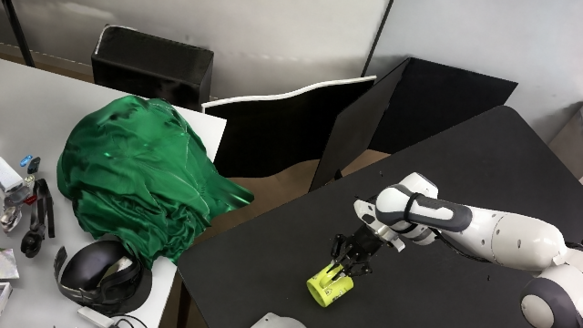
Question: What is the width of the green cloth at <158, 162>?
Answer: roughly 0.44 m

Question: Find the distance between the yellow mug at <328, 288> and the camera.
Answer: roughly 1.68 m

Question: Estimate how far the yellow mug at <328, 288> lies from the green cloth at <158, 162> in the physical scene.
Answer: roughly 0.56 m

